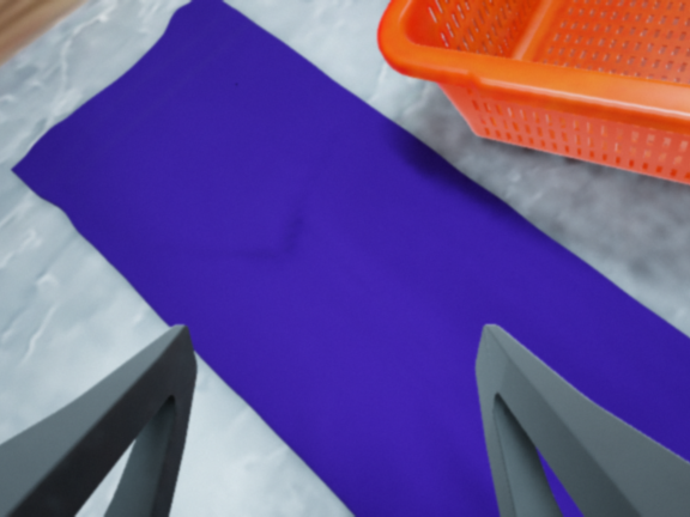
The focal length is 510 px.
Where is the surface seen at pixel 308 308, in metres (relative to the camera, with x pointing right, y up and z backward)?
(-0.024, -0.032, -0.333)

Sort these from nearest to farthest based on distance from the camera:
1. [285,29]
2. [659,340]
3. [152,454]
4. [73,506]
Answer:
1. [73,506]
2. [152,454]
3. [659,340]
4. [285,29]

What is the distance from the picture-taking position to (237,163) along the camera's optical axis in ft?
1.231

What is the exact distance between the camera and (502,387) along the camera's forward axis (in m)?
0.097

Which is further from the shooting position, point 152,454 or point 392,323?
point 392,323

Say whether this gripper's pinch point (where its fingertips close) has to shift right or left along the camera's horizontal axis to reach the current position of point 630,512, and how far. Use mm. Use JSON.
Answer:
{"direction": "right", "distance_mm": 34}

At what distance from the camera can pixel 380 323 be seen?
323 millimetres

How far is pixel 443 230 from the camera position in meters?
0.334

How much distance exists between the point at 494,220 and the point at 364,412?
0.147 meters

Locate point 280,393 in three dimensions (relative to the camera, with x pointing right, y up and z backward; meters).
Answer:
(-0.040, -0.084, -0.318)

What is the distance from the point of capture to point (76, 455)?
0.068 m

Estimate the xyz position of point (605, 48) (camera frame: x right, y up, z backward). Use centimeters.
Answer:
(17.8, 14.3, -34.2)

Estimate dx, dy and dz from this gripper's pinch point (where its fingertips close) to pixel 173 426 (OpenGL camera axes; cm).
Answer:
(-3.2, -1.4, 1.3)

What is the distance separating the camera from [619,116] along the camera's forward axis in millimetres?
208

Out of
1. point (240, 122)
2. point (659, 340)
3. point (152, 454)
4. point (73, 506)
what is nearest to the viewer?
point (73, 506)

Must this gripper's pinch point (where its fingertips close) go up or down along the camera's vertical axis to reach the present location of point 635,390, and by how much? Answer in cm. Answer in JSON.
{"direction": "down", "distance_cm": 5.6}

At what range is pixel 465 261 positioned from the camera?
325mm

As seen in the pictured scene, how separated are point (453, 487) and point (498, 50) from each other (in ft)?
0.940

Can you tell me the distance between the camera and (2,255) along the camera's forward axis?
39.3 cm

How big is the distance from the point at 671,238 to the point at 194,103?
1.147ft

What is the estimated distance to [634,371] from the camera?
11.31 inches

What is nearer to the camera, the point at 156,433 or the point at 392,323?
the point at 156,433

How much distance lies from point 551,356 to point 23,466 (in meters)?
0.286

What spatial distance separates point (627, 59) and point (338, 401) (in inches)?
11.50

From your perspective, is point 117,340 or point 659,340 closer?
point 659,340

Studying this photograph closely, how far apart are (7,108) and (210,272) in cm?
25.2

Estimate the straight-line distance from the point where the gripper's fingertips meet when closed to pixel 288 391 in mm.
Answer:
215
